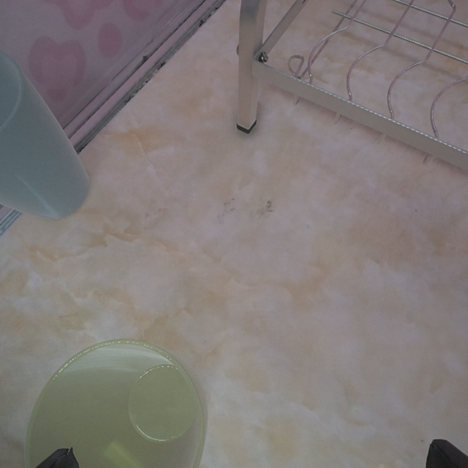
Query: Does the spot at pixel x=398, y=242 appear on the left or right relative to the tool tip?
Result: right
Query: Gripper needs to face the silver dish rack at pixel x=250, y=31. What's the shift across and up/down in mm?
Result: right 2 millimeters, up 137 millimeters
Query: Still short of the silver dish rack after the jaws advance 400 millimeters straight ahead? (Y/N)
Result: N
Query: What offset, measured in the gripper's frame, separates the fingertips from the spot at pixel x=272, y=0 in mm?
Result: right 27 millimeters, up 203 millimeters, forward 359 millimeters
